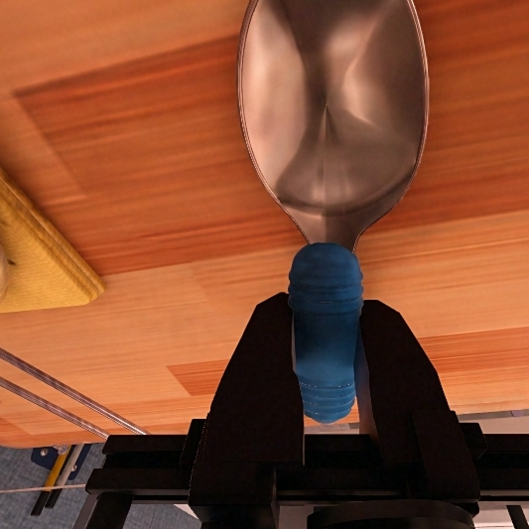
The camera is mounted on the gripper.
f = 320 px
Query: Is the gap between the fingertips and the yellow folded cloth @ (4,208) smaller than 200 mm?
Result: yes
